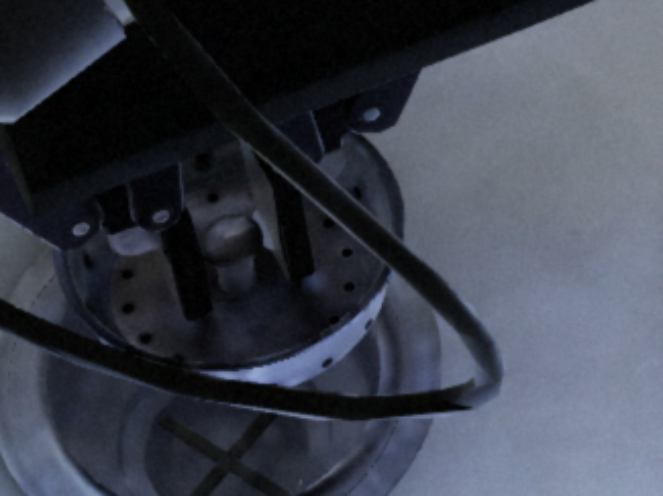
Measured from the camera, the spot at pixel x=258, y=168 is 114.7 cm away.
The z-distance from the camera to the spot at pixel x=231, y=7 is 97.5 cm.
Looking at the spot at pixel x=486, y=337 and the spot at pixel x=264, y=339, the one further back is the spot at pixel x=264, y=339.
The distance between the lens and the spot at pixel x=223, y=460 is 129.9 cm.
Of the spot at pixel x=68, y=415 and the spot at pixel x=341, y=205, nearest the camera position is the spot at pixel x=341, y=205.
